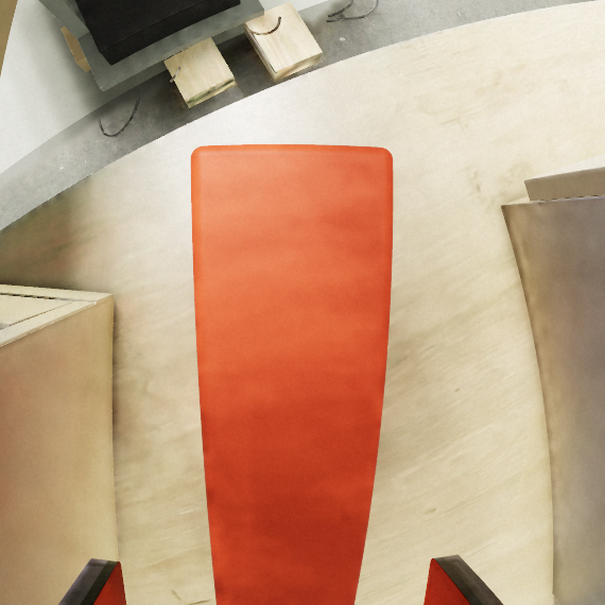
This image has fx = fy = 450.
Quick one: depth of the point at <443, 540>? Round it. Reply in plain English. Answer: The z-distance from the camera to the point at <443, 540> is 14 inches.
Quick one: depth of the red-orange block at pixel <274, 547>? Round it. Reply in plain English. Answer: The z-distance from the camera to the red-orange block at pixel <274, 547> is 4 inches.
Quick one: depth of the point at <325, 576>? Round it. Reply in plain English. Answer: The z-distance from the camera to the point at <325, 576> is 5 inches.
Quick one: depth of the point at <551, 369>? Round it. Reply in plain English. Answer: The z-distance from the camera to the point at <551, 369> is 13 inches.
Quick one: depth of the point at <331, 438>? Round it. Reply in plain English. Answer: The z-distance from the camera to the point at <331, 438> is 4 inches.
